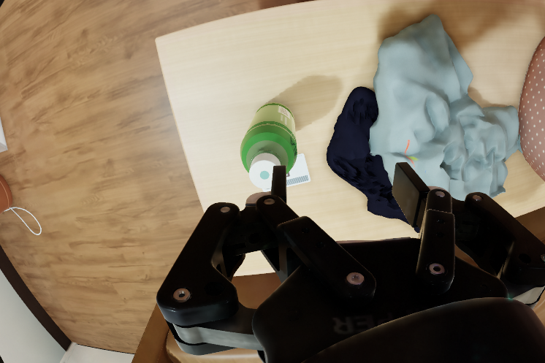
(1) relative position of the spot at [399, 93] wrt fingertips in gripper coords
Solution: 13.1cm to the right, then 0.8cm up, then 24.7cm forward
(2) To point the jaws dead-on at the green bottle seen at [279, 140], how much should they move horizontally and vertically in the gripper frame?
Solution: 4.0cm to the left, then 2.5cm down
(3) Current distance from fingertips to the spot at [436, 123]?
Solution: around 29.2cm
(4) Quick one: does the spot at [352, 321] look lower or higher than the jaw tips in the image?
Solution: lower
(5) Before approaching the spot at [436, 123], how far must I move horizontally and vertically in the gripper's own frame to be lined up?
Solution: 18.7cm to the right, then 2.9cm down
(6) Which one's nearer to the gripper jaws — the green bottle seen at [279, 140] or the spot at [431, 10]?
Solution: the green bottle seen at [279, 140]
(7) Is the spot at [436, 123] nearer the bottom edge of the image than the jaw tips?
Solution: no
